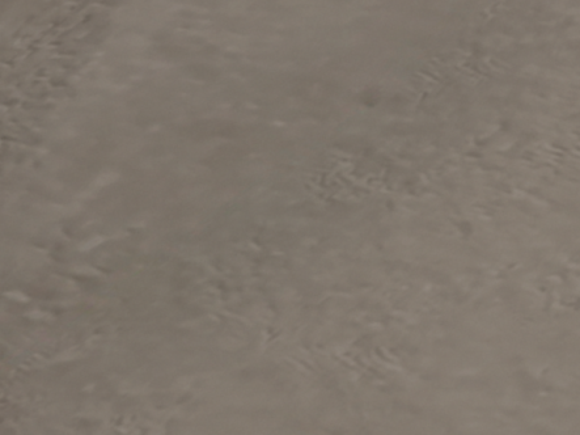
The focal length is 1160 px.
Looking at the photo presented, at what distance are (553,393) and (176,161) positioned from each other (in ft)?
0.355

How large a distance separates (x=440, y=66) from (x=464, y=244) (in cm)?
6.0

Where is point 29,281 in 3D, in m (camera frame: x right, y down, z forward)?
(-0.062, 0.015, 0.272)

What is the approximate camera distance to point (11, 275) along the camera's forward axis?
0.274 meters

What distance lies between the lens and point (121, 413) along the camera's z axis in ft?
0.804

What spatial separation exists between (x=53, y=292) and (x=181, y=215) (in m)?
0.037

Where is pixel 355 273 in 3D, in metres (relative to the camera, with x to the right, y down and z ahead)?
(0.015, 0.013, 0.267)

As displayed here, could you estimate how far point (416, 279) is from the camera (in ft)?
0.870

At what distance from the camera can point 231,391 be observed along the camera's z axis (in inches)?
9.76

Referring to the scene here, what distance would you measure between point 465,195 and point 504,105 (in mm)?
32

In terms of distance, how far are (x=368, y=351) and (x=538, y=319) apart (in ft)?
0.120

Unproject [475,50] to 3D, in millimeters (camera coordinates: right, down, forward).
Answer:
(48, -44, 312)

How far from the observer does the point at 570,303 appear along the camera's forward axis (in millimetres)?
258

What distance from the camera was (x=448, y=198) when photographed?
280 mm

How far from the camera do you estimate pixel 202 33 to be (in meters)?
0.330

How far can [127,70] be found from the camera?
32.0 cm

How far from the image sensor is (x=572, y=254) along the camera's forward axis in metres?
0.267
